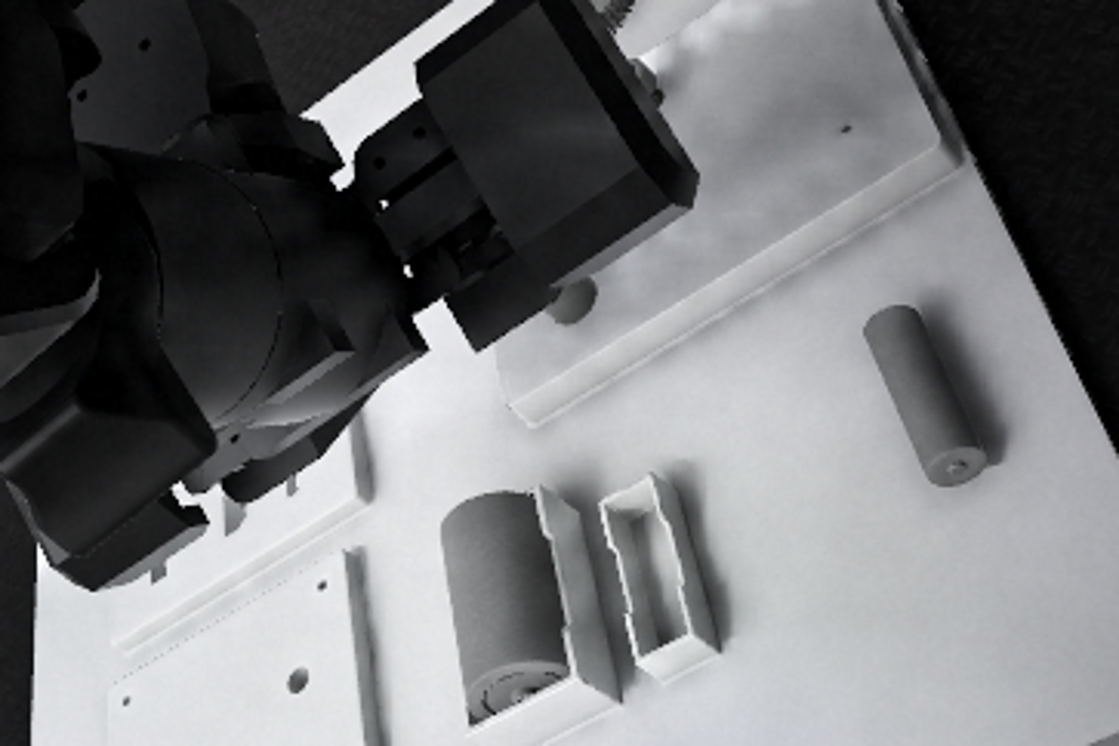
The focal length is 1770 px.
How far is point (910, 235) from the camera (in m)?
0.488
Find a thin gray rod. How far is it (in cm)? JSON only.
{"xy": [947, 463], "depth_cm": 43.3}
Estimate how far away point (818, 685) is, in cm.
44.0
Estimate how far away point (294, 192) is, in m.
0.381
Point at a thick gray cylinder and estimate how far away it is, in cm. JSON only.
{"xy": [485, 531], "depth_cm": 49.7}
